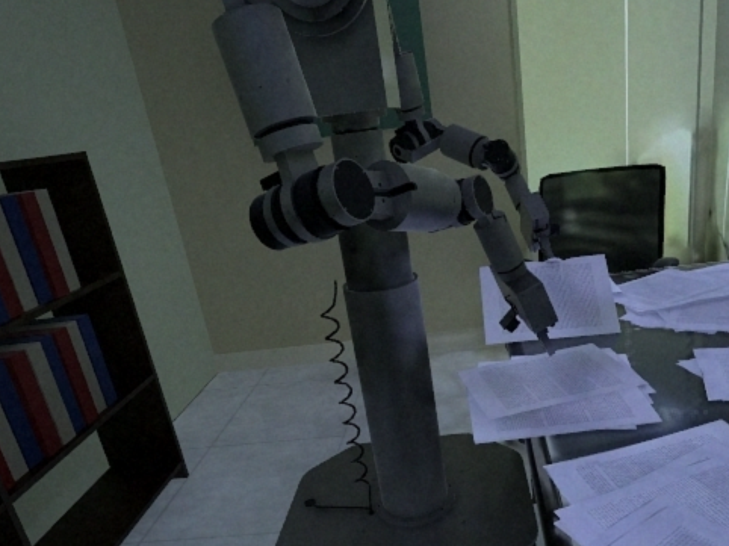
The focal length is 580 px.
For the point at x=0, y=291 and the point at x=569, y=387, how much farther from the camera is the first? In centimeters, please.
69.7
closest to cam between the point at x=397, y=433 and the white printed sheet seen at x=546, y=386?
white printed sheet seen at x=546, y=386
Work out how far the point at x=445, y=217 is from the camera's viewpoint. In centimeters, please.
79.0
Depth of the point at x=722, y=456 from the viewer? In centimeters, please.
73.5
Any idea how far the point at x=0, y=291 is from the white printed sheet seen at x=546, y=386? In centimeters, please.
146.8
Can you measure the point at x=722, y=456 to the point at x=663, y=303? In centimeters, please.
64.0
